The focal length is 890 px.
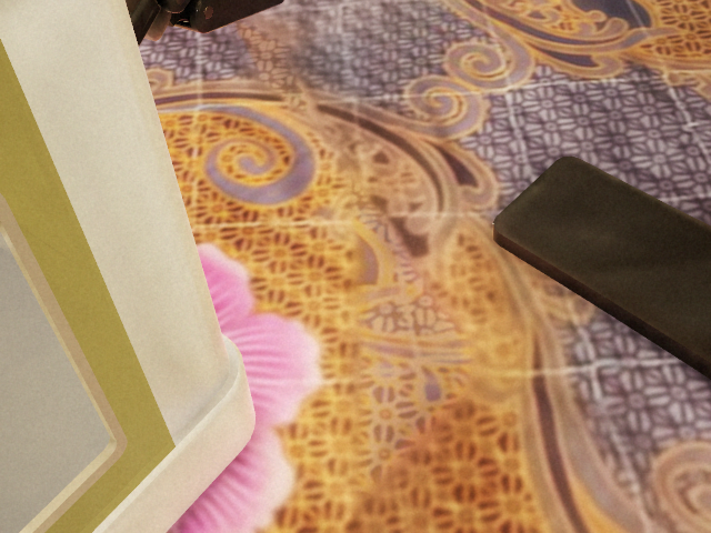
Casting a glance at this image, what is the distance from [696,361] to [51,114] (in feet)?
1.110

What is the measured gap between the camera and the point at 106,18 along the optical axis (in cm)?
25.0

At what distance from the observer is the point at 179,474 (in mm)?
390

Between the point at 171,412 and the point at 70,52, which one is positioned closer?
the point at 70,52

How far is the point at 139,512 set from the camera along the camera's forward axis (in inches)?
14.82

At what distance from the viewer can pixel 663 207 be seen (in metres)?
0.511

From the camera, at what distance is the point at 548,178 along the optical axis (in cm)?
53.2

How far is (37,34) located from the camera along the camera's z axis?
0.234 meters

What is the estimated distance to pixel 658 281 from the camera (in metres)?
0.477

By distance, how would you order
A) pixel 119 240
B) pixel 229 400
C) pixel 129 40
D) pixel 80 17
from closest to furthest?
pixel 80 17 → pixel 129 40 → pixel 119 240 → pixel 229 400

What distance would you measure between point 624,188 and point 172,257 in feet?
0.994

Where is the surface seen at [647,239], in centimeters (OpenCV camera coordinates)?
(16.3, -1.5, 49.6)

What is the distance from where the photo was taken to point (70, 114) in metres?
0.255

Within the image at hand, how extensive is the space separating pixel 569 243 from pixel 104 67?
1.019 ft

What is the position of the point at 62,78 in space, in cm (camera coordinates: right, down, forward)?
(-8.1, -5.2, 24.7)

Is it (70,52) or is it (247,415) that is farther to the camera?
(247,415)

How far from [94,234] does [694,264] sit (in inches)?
13.10
